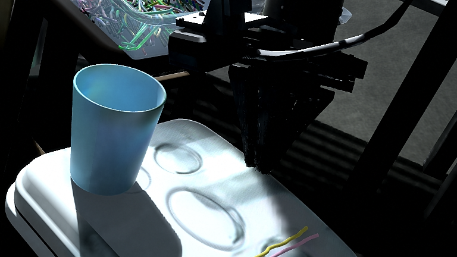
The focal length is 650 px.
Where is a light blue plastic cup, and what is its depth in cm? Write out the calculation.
Pixel: (118, 107)
Endpoints: (115, 195), (120, 65)
Size in the image = sqrt((120 - 115)^2 + (195 - 65)^2) = 130 px
Actual size: about 10.7 cm
Distance = focal length * actual size / size in the image = 650 * 10.7 / 130 = 53.5 cm
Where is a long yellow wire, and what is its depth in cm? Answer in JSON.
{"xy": [281, 243], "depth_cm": 53.8}
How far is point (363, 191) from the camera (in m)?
0.912
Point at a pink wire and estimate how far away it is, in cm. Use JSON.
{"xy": [316, 235], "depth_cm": 56.0}
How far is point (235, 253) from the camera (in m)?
0.521
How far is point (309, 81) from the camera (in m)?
0.476
